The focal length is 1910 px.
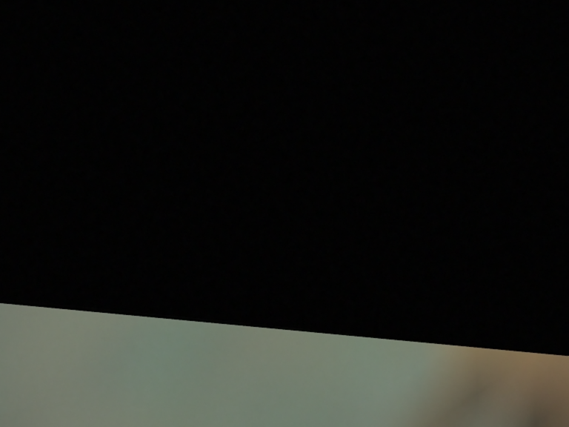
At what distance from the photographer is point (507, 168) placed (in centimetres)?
374.7

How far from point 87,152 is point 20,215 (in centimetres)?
18.0

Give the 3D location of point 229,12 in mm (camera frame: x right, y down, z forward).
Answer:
(-102, -371, 3539)

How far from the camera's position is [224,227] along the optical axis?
146.38 inches

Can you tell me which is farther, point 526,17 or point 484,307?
point 484,307

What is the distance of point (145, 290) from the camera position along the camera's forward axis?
12.308 feet

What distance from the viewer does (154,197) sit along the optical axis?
367.2cm

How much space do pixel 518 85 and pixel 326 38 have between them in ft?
1.281

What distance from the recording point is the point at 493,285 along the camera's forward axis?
385.1 centimetres

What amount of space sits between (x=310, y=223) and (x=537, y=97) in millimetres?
503

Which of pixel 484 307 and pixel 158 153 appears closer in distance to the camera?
pixel 158 153

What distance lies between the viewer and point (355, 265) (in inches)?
149.22

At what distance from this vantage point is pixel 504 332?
3900mm

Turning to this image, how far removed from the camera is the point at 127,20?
3.519 m

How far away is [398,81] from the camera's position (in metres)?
3.640

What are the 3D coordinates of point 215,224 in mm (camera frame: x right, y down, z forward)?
(-133, 21, 3713)

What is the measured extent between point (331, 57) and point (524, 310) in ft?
2.267

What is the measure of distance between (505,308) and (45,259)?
932mm

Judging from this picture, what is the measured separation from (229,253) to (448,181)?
0.452m

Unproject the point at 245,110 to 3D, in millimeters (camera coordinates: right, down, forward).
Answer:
(-74, -196, 3623)
